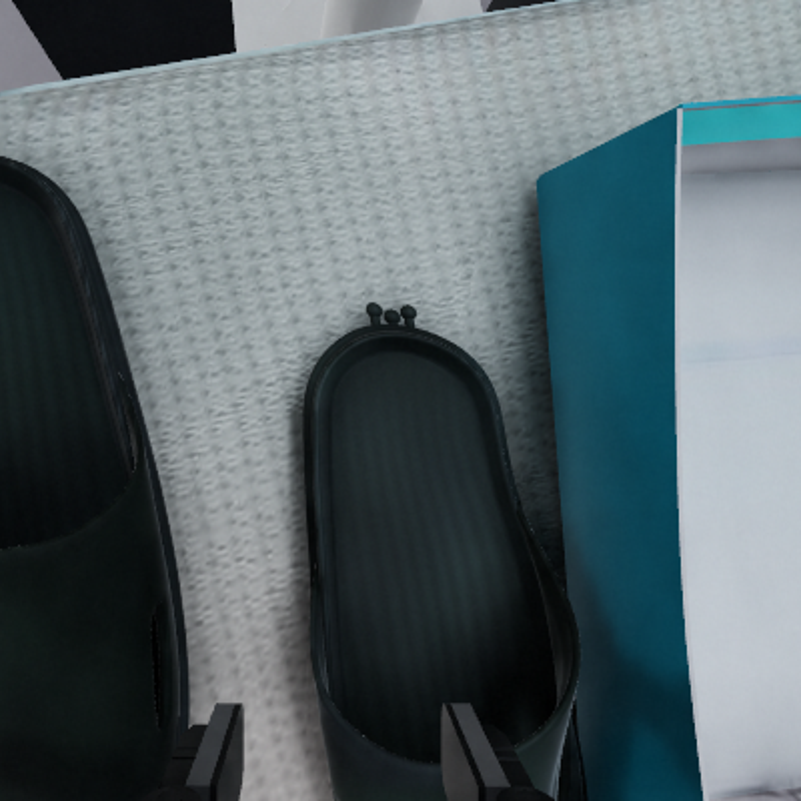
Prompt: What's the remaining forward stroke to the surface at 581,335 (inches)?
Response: 4.1 inches.

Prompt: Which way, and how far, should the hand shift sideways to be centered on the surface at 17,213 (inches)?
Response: Left: 5.2 inches.

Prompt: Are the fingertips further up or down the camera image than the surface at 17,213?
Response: Down.

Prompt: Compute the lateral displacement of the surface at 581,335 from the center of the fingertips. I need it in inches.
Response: Right: 4.1 inches.

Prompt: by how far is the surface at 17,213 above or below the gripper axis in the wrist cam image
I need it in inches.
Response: Up: 6.5 inches.

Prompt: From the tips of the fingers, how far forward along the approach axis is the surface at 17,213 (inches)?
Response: 3.9 inches.

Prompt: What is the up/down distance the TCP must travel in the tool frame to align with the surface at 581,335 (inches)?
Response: Up: 4.5 inches.

